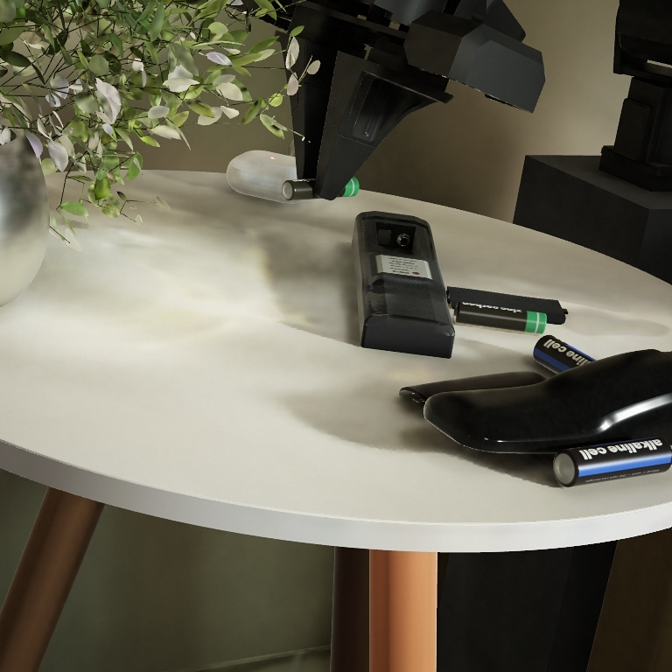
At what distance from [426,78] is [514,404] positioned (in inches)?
8.22

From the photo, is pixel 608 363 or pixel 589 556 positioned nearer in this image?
pixel 608 363

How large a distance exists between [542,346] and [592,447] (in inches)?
4.64

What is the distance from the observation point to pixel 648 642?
1.018 meters

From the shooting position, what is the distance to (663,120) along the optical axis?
40.77 inches

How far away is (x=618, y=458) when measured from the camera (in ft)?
1.776

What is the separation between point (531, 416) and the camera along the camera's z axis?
54.5 centimetres

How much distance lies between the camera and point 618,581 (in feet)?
3.432

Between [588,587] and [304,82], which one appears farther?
[588,587]

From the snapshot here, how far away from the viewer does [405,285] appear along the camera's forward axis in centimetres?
68.2

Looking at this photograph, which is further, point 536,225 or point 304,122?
point 536,225

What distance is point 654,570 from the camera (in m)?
1.009

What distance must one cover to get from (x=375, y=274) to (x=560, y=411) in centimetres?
16.3

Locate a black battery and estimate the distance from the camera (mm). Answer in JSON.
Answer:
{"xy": [293, 187], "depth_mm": 710}

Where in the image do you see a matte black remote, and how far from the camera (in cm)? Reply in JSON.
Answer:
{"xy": [387, 263], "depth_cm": 70.3}

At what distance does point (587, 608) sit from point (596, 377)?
582 millimetres

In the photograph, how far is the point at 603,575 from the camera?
1.106 meters

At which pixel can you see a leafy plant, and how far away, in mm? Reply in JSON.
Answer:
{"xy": [88, 66], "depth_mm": 591}

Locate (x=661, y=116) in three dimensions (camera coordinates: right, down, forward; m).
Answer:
(0.232, -0.156, 1.034)

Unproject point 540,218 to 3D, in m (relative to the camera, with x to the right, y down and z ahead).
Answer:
(0.153, -0.088, 1.087)
